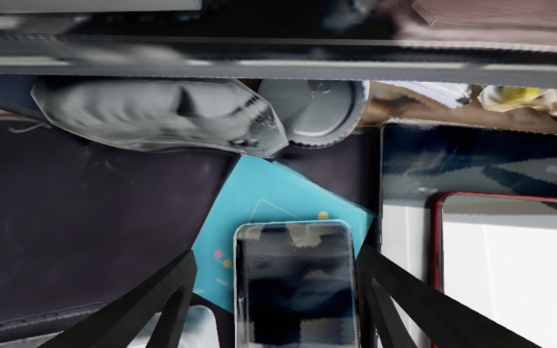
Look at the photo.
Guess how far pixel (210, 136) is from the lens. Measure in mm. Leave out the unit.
96
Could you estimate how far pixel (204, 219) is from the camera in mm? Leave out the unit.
131
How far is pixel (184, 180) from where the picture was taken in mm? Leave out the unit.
133
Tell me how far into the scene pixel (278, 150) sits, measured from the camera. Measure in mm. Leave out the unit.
126
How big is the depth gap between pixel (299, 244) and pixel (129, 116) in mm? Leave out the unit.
31
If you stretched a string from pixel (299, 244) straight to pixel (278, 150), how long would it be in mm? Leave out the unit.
55
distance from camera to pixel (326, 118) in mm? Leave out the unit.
123
